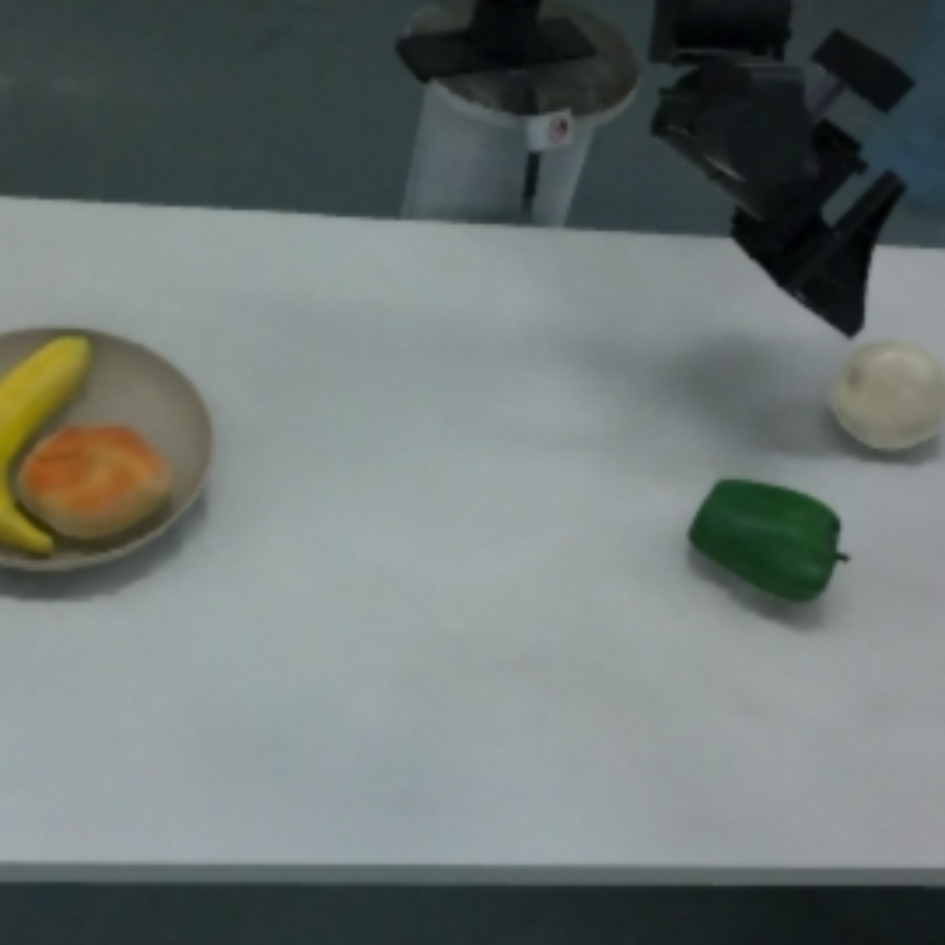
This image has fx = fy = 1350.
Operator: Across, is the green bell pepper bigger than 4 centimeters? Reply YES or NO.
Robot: YES
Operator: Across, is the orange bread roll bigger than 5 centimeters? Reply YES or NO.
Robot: YES
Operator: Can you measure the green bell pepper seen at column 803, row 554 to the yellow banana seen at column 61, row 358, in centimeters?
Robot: Approx. 52.6 centimeters
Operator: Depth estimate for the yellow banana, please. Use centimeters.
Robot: Approx. 96.8 centimeters
